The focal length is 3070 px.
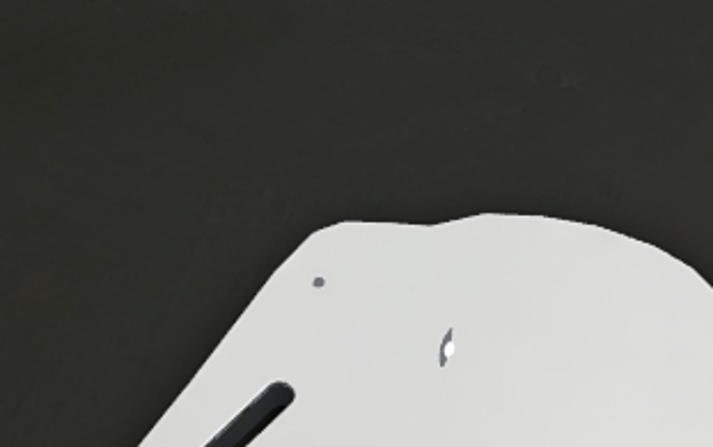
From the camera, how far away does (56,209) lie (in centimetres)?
99.7

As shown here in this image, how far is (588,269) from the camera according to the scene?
95.6cm

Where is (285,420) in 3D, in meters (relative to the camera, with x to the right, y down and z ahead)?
(-0.022, 0.060, 0.932)

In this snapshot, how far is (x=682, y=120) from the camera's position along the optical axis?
3.294 feet

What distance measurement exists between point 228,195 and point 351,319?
0.237 feet

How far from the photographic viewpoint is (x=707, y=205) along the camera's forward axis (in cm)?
98.6

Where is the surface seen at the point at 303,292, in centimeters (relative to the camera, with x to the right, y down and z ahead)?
(-1.6, 2.1, 95.7)

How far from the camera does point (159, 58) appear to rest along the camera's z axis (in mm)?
1027

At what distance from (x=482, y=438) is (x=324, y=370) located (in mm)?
54

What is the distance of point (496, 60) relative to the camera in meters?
1.020

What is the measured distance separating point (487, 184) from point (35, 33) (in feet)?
0.536

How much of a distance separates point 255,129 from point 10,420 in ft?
0.427

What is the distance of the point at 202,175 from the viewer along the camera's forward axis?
39.41 inches

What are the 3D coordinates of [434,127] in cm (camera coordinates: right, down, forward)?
(2.6, -3.2, 100.7)

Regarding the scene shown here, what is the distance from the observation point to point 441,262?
96.0cm

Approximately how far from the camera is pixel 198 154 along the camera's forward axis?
100.6 centimetres
